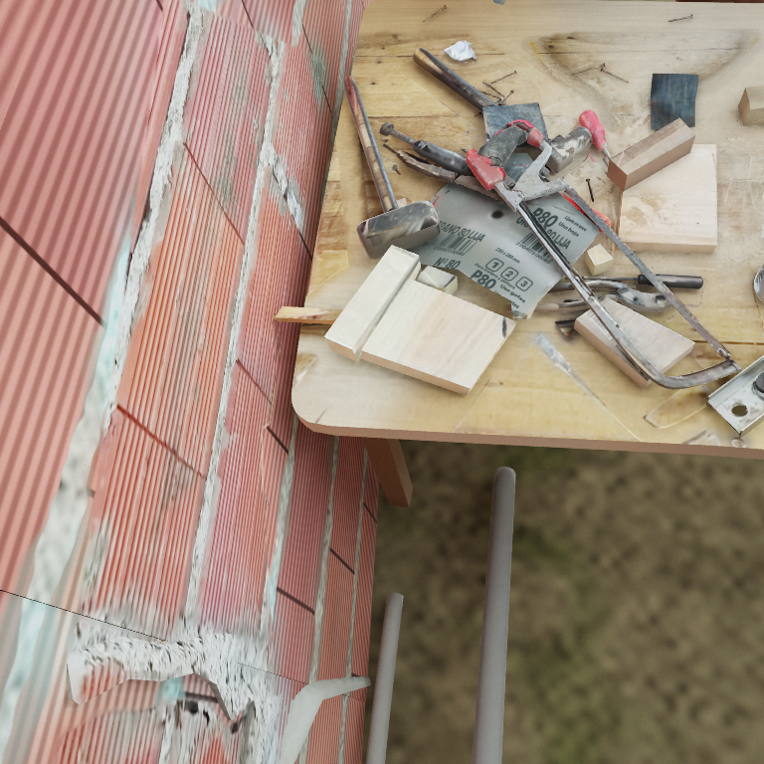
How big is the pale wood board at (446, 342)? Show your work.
Real span ≈ 14.5 cm
Edges: (383, 317), (491, 360)
Apparent span = √((491 - 383)² + (360 - 317)²) = 116 px
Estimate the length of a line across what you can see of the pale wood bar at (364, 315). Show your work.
Real span ≈ 16.0 cm
Edges: (338, 353), (410, 251)
Apparent span = √((410 - 338)² + (353 - 251)²) = 125 px
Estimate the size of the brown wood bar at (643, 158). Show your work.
Real span ≈ 12.3 cm
Edges: (609, 179), (692, 131)
Apparent span = √((692 - 609)² + (179 - 131)²) = 96 px
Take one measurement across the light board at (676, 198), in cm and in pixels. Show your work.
Real span ≈ 12.4 cm
Edges: (620, 198), (717, 198)
Apparent span = 717 - 620 = 97 px
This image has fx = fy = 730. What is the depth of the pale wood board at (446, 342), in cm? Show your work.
Distance from the camera = focal length × real span / apparent span = 730 × 14.5 / 116 = 91.2 cm
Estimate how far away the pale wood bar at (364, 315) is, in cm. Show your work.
Distance from the camera = focal length × real span / apparent span = 730 × 16.0 / 125 = 93.4 cm
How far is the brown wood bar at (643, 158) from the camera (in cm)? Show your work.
Distance from the camera = focal length × real span / apparent span = 730 × 12.3 / 96 = 93.5 cm
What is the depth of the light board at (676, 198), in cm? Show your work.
Distance from the camera = focal length × real span / apparent span = 730 × 12.4 / 97 = 93.3 cm
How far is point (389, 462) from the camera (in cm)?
136.7
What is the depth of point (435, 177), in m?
1.048
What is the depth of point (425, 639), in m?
1.505
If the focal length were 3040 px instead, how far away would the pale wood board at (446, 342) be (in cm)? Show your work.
Distance from the camera = focal length × real span / apparent span = 3040 × 14.5 / 116 = 380.0 cm
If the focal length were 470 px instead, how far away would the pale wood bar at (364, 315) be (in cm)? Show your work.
Distance from the camera = focal length × real span / apparent span = 470 × 16.0 / 125 = 60.2 cm
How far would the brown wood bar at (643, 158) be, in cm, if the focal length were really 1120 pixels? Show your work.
Distance from the camera = focal length × real span / apparent span = 1120 × 12.3 / 96 = 143.5 cm
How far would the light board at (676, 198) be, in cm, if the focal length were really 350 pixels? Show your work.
Distance from the camera = focal length × real span / apparent span = 350 × 12.4 / 97 = 44.7 cm
